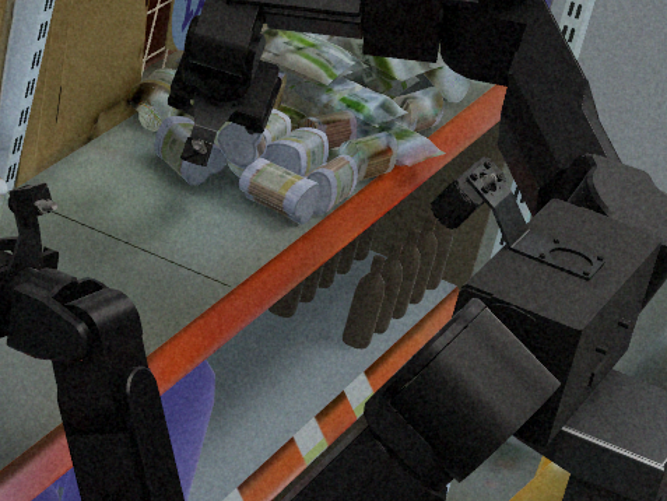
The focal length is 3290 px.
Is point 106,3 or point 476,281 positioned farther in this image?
point 106,3

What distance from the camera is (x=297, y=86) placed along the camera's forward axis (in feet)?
12.650

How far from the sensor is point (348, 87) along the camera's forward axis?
3867mm

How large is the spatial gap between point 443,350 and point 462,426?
6.4cm

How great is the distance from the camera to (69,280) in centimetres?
279.8

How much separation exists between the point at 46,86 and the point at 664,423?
2.914ft

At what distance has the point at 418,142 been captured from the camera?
3843mm

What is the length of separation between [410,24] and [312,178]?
0.341 m

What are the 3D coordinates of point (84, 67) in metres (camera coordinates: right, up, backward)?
(-0.271, 0.199, -3.595)

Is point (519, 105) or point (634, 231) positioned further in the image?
point (519, 105)

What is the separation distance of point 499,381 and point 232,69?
2.486 ft

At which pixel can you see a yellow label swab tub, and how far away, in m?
[264,174], 3.602 m

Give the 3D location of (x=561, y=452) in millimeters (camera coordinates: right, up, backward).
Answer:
(201, -178, -2900)

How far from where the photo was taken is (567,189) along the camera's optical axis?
10.293ft

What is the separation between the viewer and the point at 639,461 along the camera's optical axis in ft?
9.434

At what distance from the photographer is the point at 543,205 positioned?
10.411 feet

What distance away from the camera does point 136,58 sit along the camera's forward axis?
3.728 metres

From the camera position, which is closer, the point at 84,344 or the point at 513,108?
the point at 84,344
